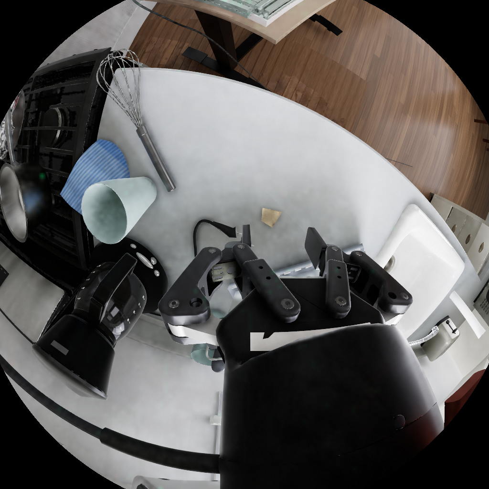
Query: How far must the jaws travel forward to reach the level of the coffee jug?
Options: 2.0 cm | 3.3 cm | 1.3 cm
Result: 3.3 cm
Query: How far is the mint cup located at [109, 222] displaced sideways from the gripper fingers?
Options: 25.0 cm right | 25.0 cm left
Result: 25.0 cm left
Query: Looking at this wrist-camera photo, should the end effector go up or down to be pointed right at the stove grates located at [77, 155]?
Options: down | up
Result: up
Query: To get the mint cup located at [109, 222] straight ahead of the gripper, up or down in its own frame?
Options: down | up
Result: down
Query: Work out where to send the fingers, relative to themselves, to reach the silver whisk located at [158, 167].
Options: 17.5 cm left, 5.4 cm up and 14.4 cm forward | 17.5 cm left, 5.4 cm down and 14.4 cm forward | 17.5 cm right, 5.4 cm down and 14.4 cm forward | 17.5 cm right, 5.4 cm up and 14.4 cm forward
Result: 17.5 cm left, 5.4 cm up and 14.4 cm forward
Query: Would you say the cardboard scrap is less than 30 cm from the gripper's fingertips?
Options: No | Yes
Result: Yes
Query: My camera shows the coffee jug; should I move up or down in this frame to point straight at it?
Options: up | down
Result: down
